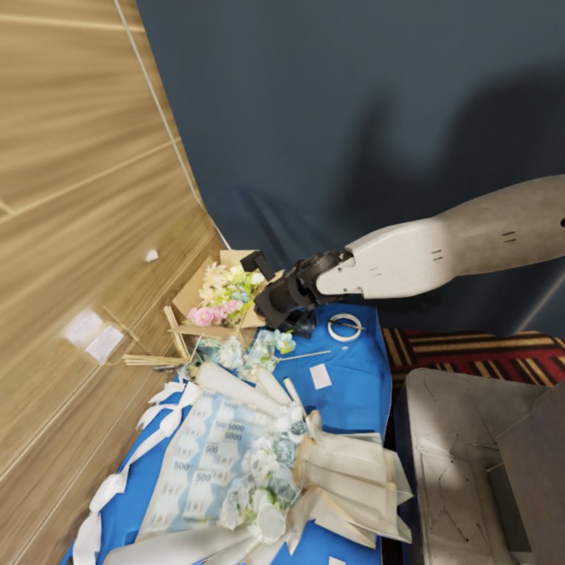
Prompt: Tell me how far into the scene the white ribbon at (166, 424) sits, measured from the camera. (Unit: cm) No need to be exact.
Response: 56 cm.

Prompt: what is distance of pixel (335, 426) to the camera
(Unit: cm) No need to be exact.
Response: 51 cm.

Prompt: How far does the money bouquet at (351, 485) lie from the point of view of this shot, in cm? No need to be exact.
Response: 38 cm.

Prompt: Which one is less deep in the scene, pixel (341, 93) or pixel (166, 173)?
Response: Pixel (341, 93).

Prompt: The white artificial flower at (234, 359) or pixel (203, 225), which one's closer?
Response: The white artificial flower at (234, 359).

